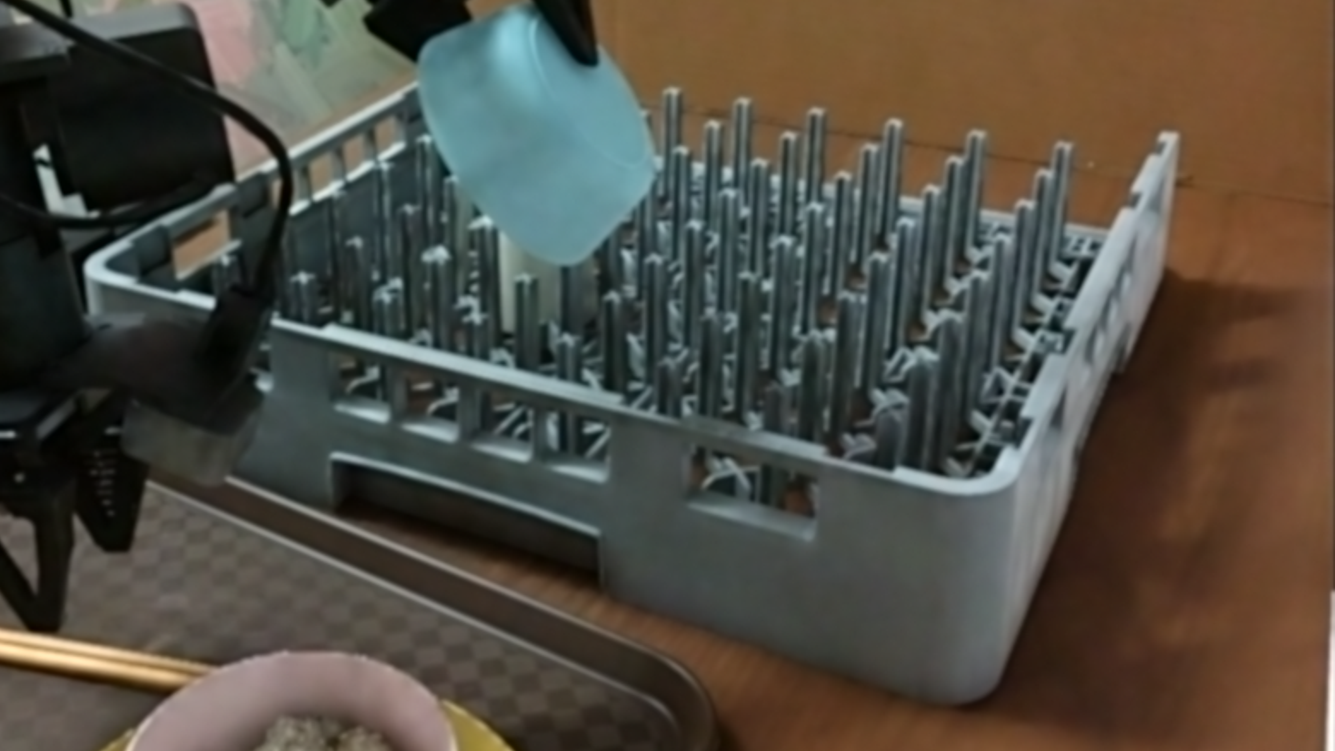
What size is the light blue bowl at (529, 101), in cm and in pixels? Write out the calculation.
Actual size ≈ 10.8 cm
Edges: (469, 22), (609, 233)
Size in pixels = √((609 - 469)² + (233 - 22)²) = 253 px
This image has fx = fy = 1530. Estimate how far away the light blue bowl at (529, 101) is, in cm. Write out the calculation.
Depth = focal length × actual size / size in pixels = 1530 × 10.8 / 253 = 65.3 cm
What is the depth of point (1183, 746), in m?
0.61
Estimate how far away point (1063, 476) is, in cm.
73.6
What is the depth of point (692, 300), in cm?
88.5
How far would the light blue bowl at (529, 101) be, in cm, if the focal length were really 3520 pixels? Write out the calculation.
Depth = focal length × actual size / size in pixels = 3520 × 10.8 / 253 = 150.3 cm
